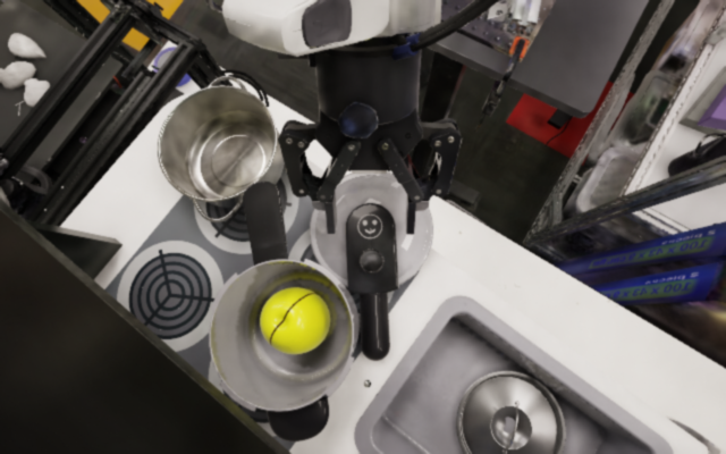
- How far is the yellow ball at column 314, row 326 from me, looking through this camera?
- Relative to the camera, the yellow ball at column 314, row 326 sits at a depth of 33.9 centimeters.
- Depth to the silver metal pan at column 219, row 154, please.
- The silver metal pan at column 219, row 154 appears at a camera distance of 43.4 centimeters.
- Where along the depth axis is the spot at column 442, row 136, counting from the camera?
- The estimated depth of the spot at column 442, row 136 from the camera is 29.0 centimeters.
- Estimate the camera's range to the spot at column 114, row 396.
- The z-distance from the camera to the spot at column 114, row 396 is 19.1 centimeters.
- Is the spot at column 581, row 182 out past 230 centimeters from the camera? (yes/no)
- No.
